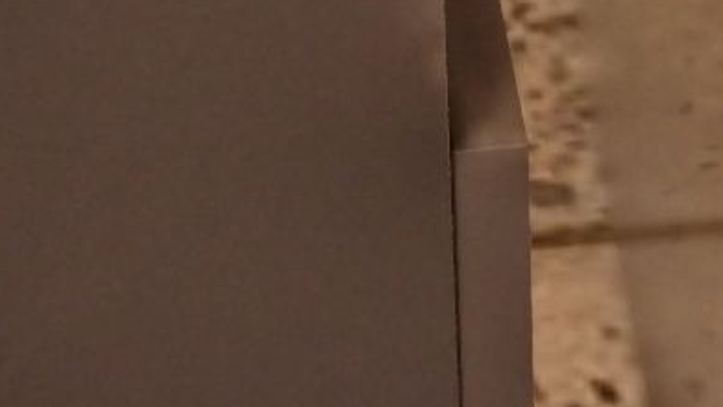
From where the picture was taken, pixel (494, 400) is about 1.23 metres away.
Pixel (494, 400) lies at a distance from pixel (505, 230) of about 0.06 metres.
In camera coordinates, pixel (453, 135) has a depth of 1.18 metres.
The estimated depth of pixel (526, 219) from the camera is 1.20 metres.
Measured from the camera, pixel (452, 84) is 1.20 metres away.
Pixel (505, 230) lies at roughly 1.20 metres from the camera.
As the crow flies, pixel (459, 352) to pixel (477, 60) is 0.08 metres.
